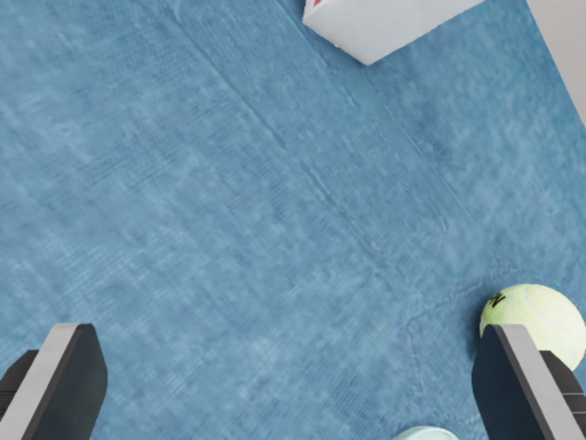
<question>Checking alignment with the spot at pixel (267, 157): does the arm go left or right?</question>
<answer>Going by the photo, left.</answer>
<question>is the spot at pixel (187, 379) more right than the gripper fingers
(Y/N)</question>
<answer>N</answer>
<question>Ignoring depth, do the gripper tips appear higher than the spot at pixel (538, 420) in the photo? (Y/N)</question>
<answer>Y.</answer>
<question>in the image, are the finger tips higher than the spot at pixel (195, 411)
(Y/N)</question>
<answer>Y.</answer>
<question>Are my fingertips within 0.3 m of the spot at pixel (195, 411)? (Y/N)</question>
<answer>Y</answer>
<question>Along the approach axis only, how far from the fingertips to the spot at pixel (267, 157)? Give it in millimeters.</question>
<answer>Roughly 167 mm ahead of the tips.</answer>
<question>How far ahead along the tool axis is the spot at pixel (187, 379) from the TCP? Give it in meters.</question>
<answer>Approximately 0.070 m.</answer>
